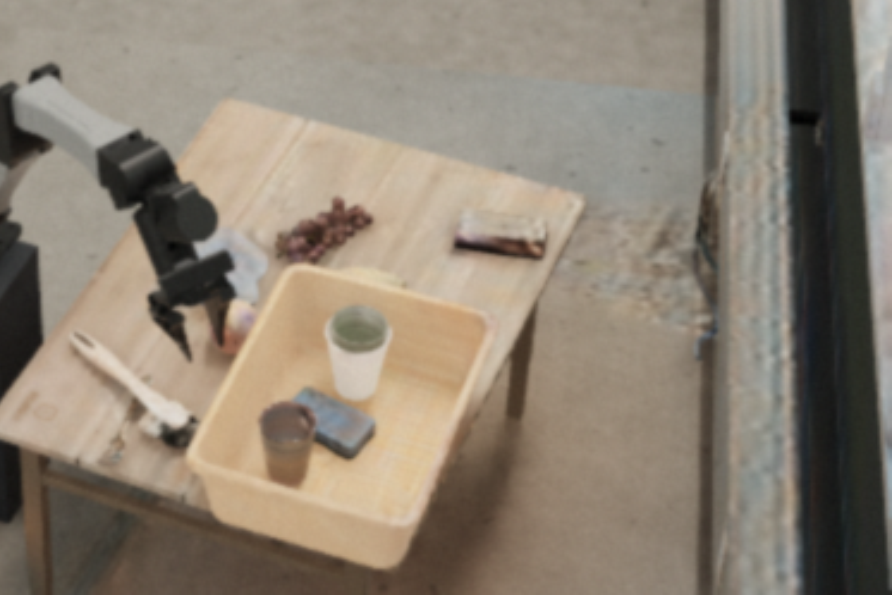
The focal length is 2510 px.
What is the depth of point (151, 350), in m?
3.443
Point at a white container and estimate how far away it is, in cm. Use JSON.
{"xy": [362, 369], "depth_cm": 331.8}
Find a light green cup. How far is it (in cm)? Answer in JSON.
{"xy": [345, 328], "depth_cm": 336.2}
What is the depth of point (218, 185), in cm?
372.1
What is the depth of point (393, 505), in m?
3.221
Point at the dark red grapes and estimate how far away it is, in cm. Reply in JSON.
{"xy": [288, 244], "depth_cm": 357.2}
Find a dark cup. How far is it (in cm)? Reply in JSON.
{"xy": [292, 431], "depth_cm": 325.1}
